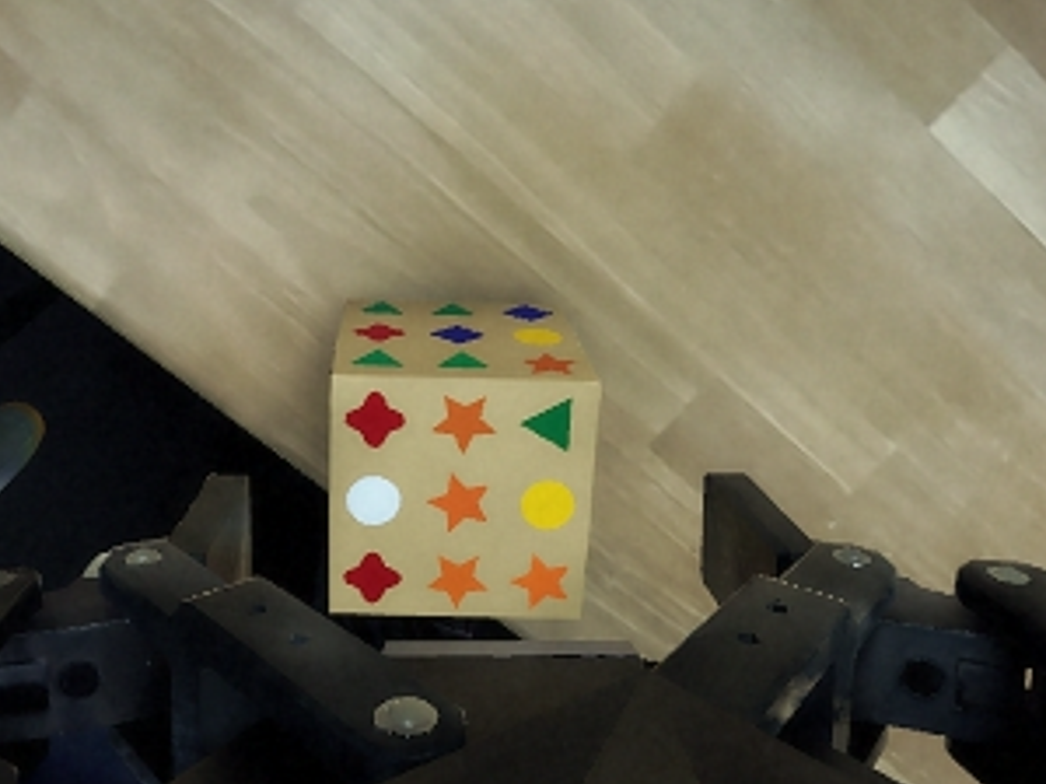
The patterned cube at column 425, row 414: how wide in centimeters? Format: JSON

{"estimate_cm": 5.6}

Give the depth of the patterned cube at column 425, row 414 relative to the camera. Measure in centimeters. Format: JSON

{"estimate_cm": 19.5}

